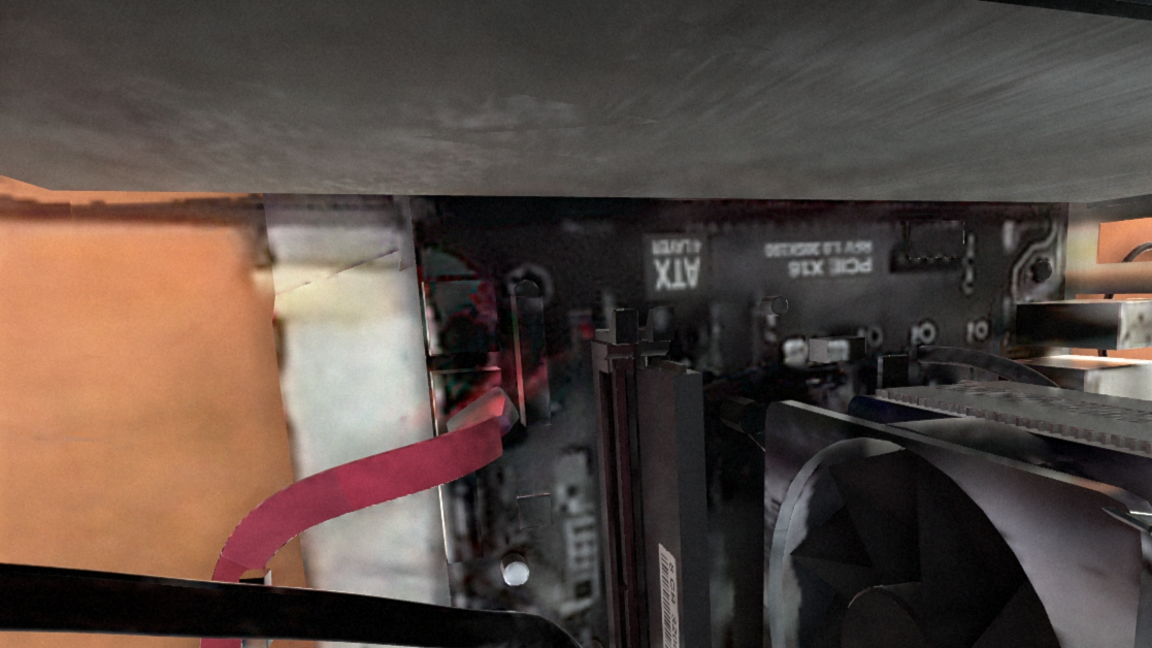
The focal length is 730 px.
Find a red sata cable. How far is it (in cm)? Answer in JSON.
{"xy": [427, 472], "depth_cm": 13.1}
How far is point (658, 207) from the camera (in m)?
0.179
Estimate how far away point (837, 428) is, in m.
0.138
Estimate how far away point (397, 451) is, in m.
0.128
